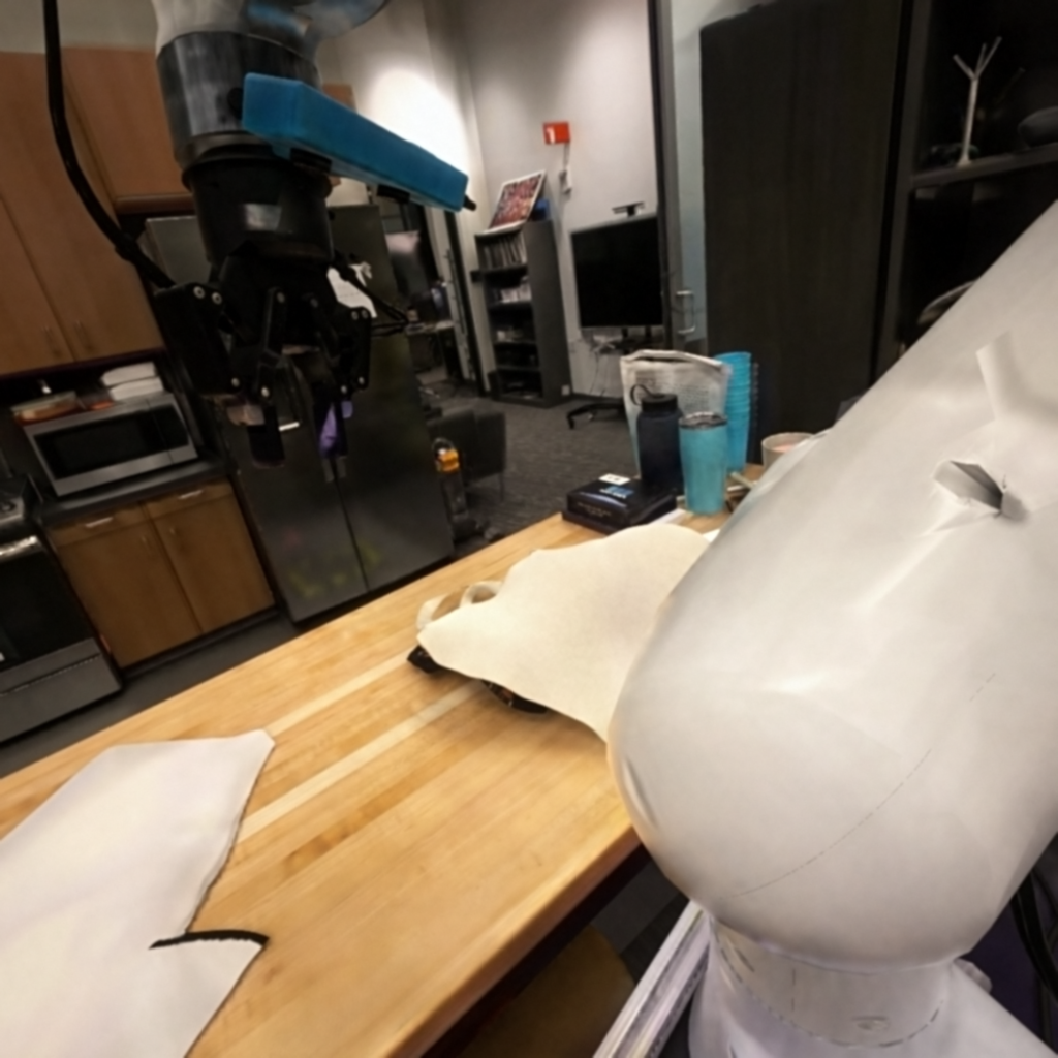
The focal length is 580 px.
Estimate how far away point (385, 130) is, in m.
0.298
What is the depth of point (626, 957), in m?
1.352
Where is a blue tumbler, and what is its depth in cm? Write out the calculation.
Position in the image: (701, 454)
Edge pixels: (681, 465), (726, 465)
Apparent size = 726 - 681 = 45 px
Actual size: about 7.9 cm
Depth = focal length * actual size / apparent size = 580 * 7.9 / 45 = 101.8 cm
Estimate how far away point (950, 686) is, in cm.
11.9
